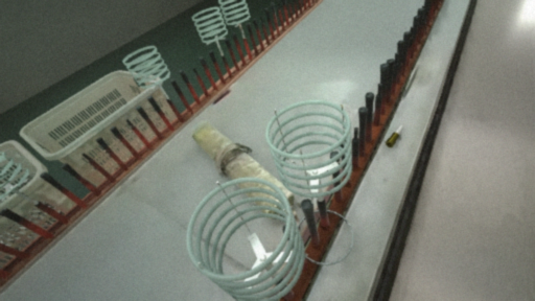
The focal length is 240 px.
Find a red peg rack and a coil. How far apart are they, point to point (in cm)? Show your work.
Red peg rack: pixel (37, 230), depth ≈ 65.5 cm
Coil: pixel (271, 257), depth ≈ 20.8 cm
Offset in the image plane ≈ 63.2 cm
Depth offset = 65.5 − 20.8 = 44.7 cm
Distance = √(offset in the image plane² + depth offset²) = √(63.2² + 44.7²) = 77.4 cm
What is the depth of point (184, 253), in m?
0.56
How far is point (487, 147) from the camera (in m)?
0.76
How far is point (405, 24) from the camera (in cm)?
103.7
